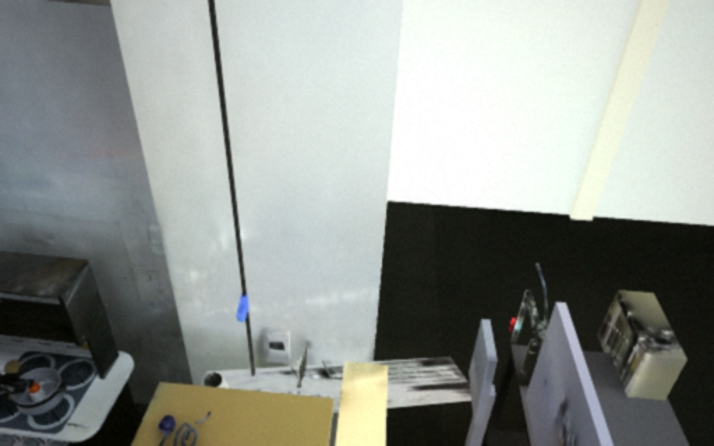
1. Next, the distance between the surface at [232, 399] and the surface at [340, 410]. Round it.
Approximately 0.2 metres
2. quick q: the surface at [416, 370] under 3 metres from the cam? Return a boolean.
True
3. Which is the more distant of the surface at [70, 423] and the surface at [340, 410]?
The surface at [70, 423]
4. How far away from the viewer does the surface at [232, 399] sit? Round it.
Approximately 1.0 metres
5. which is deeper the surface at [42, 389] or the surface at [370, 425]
The surface at [42, 389]
